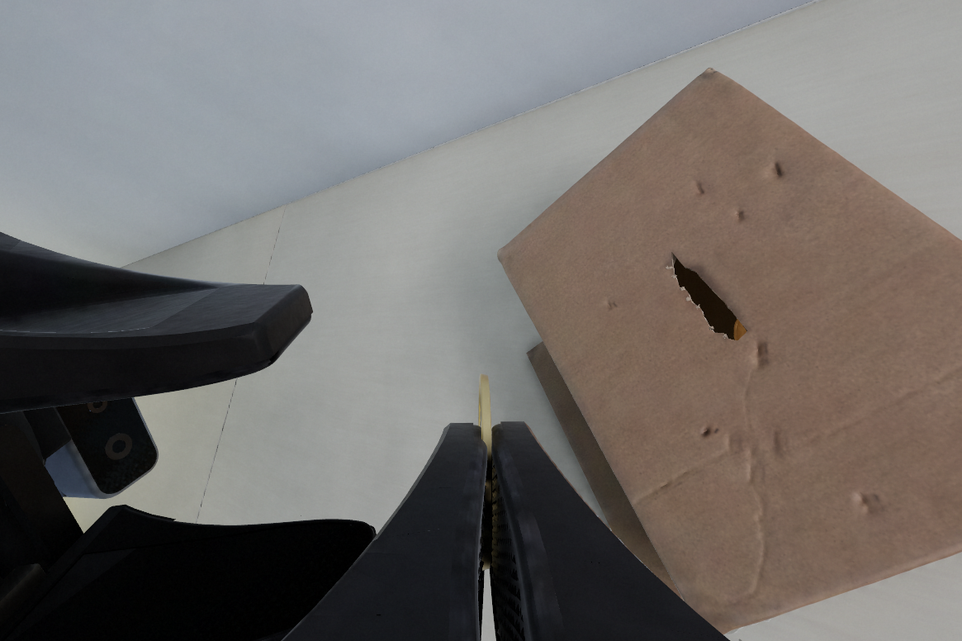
What's the forward offset of the brown cardboard box near (862,405) from the fingertips along the tool axis?
[A] 4.0 cm [B] 2.7 cm [C] 5.8 cm [D] 8.4 cm
-> [C]
What's the left-right separation from the fingertips to the brown cardboard box near (862,405)?
[A] left 12.0 cm [B] right 12.0 cm
-> [B]
